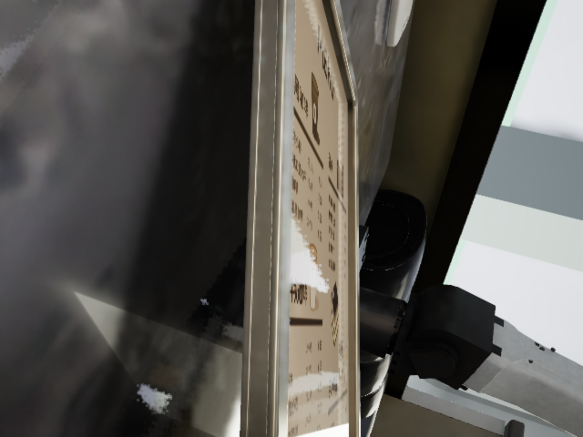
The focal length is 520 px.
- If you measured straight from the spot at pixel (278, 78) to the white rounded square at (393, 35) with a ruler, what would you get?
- 34.6 cm.
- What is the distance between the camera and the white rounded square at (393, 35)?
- 43.8 cm.
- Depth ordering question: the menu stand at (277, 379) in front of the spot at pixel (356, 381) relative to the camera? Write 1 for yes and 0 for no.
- 1
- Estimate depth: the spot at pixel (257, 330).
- 11.6 cm.
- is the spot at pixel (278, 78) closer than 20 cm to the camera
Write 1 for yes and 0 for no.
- 1
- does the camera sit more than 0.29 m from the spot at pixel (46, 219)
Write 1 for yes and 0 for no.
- 0
